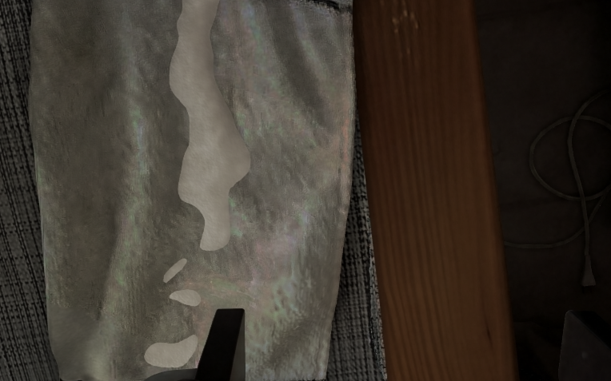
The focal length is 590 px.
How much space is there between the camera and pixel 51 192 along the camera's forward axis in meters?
0.29

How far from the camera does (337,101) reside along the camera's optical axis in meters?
0.29

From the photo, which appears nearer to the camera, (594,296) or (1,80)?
(1,80)

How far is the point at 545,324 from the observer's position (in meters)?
1.00

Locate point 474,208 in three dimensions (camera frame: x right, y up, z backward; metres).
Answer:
(0.091, -0.009, -0.313)

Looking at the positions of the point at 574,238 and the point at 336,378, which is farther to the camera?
the point at 574,238

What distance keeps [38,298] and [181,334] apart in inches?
3.18

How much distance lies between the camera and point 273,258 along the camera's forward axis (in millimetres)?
307

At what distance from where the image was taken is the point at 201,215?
1.019 ft

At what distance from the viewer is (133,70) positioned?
0.956ft

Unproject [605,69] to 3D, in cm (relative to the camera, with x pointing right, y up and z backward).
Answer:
(46.5, 18.7, -89.9)

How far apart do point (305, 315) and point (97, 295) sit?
112 millimetres

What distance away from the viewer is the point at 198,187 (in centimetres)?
30.7

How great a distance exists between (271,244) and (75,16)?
5.68 inches

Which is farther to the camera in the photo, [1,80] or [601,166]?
[601,166]

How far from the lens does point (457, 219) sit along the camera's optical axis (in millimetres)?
314

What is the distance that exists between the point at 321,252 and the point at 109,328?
12.3 centimetres
